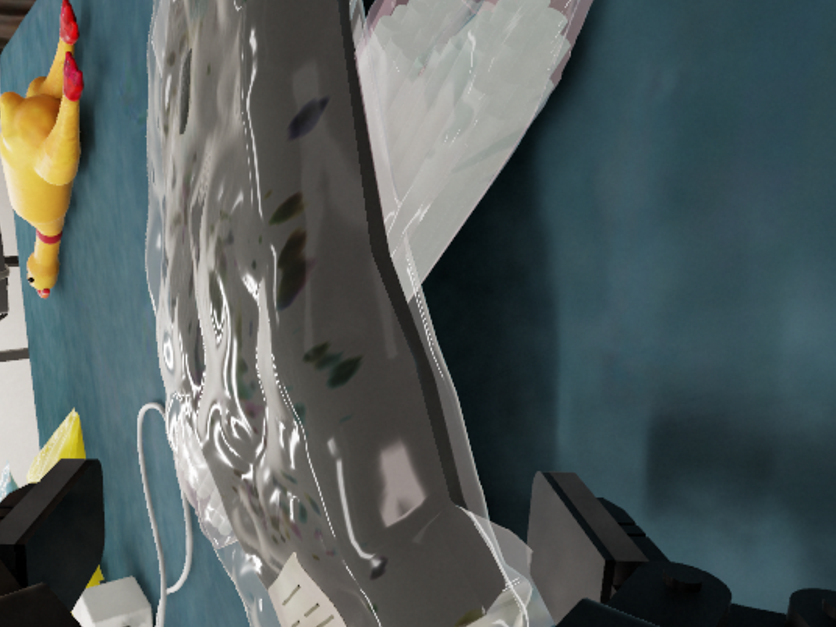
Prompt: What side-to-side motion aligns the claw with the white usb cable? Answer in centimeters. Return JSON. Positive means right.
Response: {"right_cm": -11.1}

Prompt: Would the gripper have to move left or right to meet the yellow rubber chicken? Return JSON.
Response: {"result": "left"}

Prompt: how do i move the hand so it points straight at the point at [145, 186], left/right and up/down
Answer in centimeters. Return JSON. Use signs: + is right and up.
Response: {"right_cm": -10.3, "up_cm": 6.0}

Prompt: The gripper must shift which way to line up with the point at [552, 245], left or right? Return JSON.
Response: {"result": "right"}

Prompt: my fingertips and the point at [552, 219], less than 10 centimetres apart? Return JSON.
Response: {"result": true}

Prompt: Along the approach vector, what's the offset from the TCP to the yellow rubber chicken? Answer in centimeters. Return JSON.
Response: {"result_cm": 39.0}

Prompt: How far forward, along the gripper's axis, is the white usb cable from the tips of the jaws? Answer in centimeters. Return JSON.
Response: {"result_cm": 30.8}

